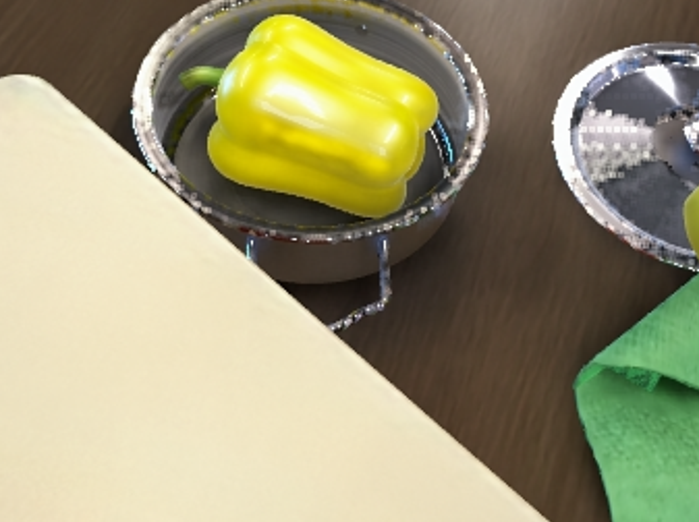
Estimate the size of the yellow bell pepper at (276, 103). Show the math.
Physical span ≈ 7.0 cm
Edges: (201, 66), (414, 172)
Apparent span = √((414 - 201)² + (172 - 66)²) = 238 px
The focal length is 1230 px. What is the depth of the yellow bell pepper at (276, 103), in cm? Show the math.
Depth = focal length × physical span / apparent span = 1230 × 7.0 / 238 = 36.2 cm
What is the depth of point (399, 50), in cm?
38.3
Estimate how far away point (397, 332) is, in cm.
33.8
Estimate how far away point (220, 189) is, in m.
0.36
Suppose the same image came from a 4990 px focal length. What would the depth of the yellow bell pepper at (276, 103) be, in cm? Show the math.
Depth = focal length × physical span / apparent span = 4990 × 7.0 / 238 = 146.8 cm
